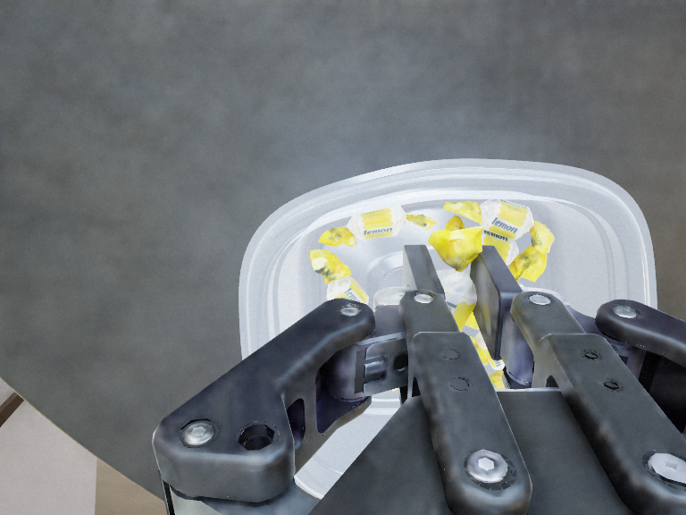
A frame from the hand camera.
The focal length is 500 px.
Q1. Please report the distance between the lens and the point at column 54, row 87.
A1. 8.9 inches.

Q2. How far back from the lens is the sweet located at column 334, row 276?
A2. 9.8 inches.

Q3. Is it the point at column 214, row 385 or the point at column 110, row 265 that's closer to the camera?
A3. The point at column 214, row 385.

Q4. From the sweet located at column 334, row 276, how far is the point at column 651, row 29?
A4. 6.9 inches.

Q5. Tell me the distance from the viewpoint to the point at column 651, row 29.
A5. 8.3 inches.

